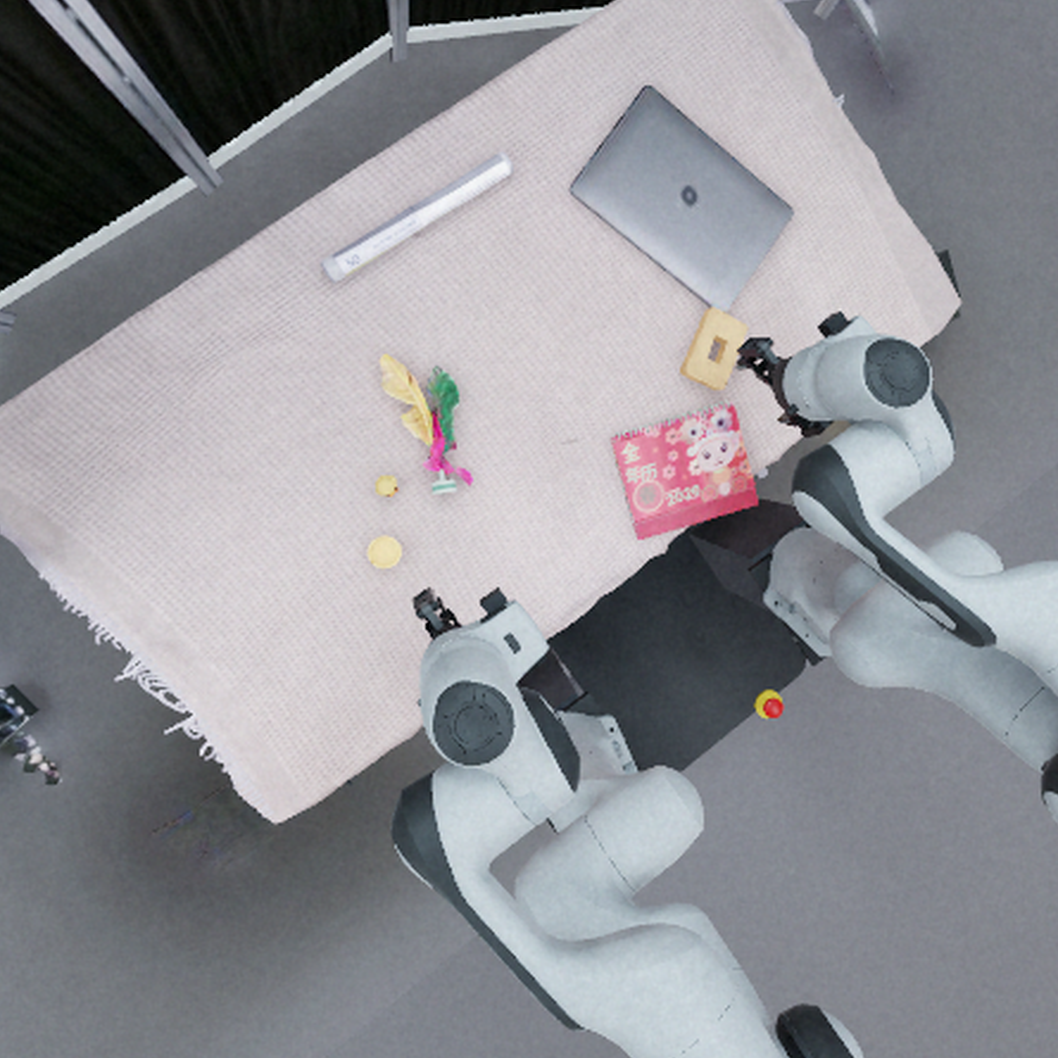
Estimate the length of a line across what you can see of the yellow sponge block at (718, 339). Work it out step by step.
Actual span ≈ 11.9 cm
Opposite edges: (700, 382), (729, 314)
Span in pixels = √((729 − 700)² + (382 − 314)²) = 74 px
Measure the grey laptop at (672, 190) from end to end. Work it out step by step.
Actual span ≈ 31.3 cm
Opposite edges: (606, 136), (760, 262)
Span in pixels = √((760 − 606)² + (262 − 136)²) = 199 px
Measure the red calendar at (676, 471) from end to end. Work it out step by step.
Actual span ≈ 21.4 cm
Opposite edges: (623, 487), (746, 452)
Span in pixels = √((746 − 623)² + (487 − 452)²) = 128 px
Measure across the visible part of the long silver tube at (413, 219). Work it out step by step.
Actual span ≈ 32.0 cm
Opposite edges: (325, 273), (510, 160)
Span in pixels = √((510 − 325)² + (273 − 160)²) = 217 px
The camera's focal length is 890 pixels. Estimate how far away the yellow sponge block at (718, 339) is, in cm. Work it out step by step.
Distance from the camera = focal length × actual span / span in pixels = 890 × 11.9 / 74 = 143.1 cm
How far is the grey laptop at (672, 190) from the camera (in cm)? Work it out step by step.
Distance from the camera = focal length × actual span / span in pixels = 890 × 31.3 / 199 = 140.0 cm
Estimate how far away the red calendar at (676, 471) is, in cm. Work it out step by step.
Distance from the camera = focal length × actual span / span in pixels = 890 × 21.4 / 128 = 148.8 cm
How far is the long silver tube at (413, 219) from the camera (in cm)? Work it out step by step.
Distance from the camera = focal length × actual span / span in pixels = 890 × 32.0 / 217 = 131.2 cm
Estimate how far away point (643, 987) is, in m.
0.74
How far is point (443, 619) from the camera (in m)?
0.98
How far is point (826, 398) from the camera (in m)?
0.93
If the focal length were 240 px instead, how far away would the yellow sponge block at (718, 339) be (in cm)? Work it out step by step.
Distance from the camera = focal length × actual span / span in pixels = 240 × 11.9 / 74 = 38.6 cm
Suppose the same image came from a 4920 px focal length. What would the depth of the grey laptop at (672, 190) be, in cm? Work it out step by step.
Distance from the camera = focal length × actual span / span in pixels = 4920 × 31.3 / 199 = 773.8 cm
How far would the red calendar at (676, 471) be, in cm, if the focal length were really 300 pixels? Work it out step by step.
Distance from the camera = focal length × actual span / span in pixels = 300 × 21.4 / 128 = 50.2 cm
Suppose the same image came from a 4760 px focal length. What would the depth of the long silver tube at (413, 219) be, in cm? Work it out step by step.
Distance from the camera = focal length × actual span / span in pixels = 4760 × 32.0 / 217 = 701.9 cm
